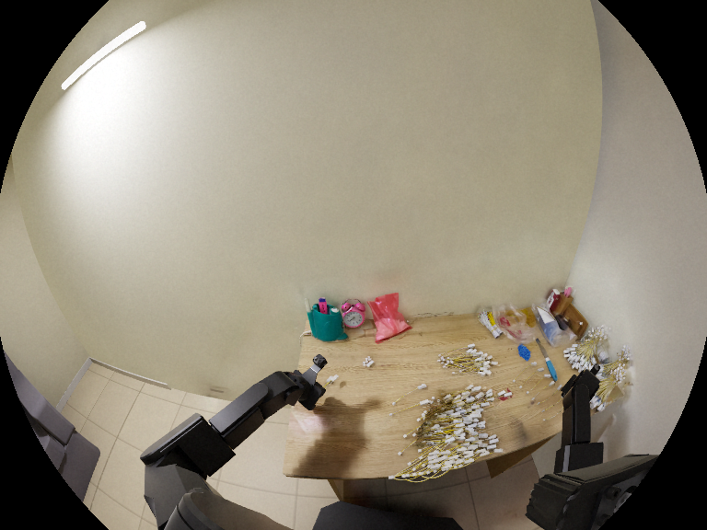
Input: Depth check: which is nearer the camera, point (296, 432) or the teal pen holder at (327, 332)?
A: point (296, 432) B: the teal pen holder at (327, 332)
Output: A
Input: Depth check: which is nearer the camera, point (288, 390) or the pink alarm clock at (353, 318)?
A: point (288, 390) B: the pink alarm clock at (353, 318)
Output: A
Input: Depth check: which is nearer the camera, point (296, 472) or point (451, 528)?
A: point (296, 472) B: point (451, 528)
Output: A
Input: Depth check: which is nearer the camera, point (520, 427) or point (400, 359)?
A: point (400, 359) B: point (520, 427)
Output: B
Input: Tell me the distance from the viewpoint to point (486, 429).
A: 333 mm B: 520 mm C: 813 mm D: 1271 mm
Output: B
